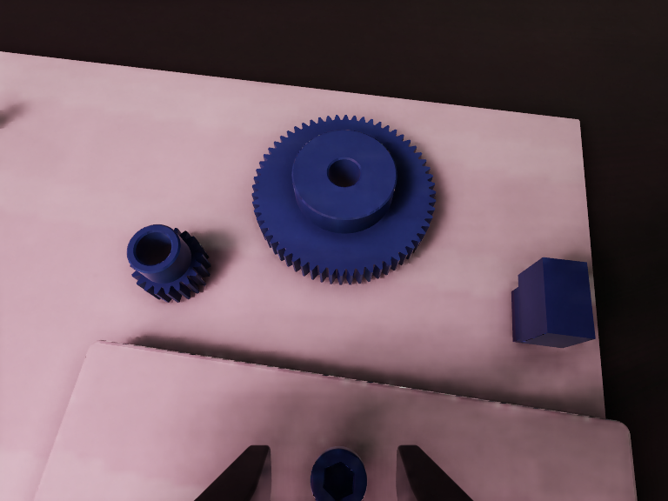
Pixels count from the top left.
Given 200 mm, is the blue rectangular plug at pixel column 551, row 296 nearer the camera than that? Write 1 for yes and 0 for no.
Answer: 1
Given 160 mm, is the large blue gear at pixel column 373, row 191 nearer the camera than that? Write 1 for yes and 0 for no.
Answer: 1
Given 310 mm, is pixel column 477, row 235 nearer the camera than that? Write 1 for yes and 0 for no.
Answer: 1
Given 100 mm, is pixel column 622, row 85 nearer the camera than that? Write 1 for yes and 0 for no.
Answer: 0
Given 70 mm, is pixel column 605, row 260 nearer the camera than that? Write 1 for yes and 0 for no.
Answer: 0
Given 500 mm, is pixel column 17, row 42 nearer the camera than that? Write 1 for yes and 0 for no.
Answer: 1
